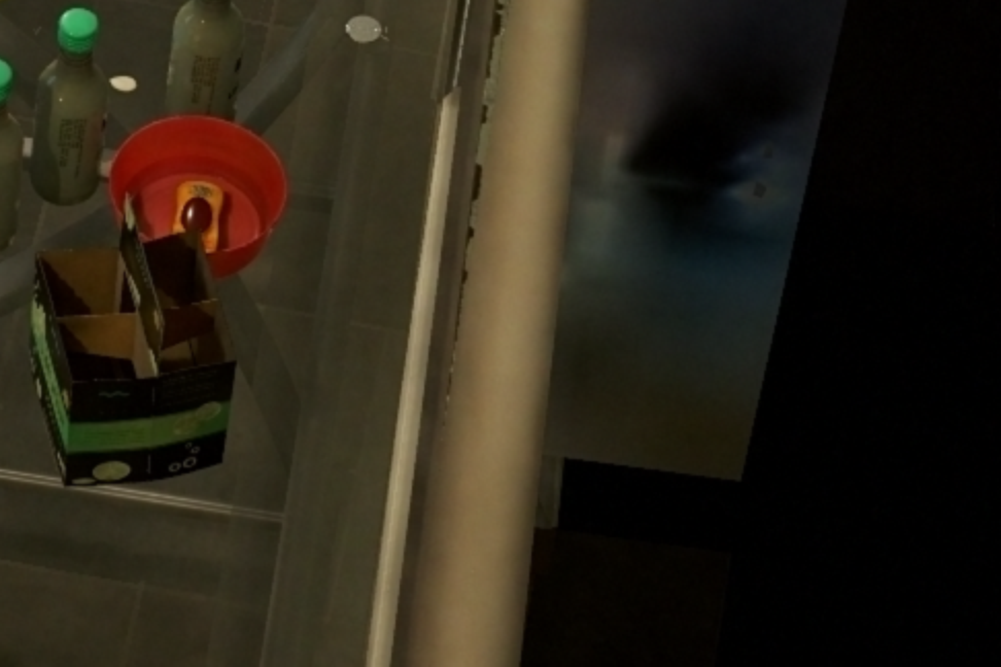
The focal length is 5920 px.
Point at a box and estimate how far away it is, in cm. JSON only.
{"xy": [124, 390], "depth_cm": 377.8}
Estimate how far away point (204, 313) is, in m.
3.832
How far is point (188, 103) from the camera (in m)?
4.018
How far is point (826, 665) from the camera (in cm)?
472.3
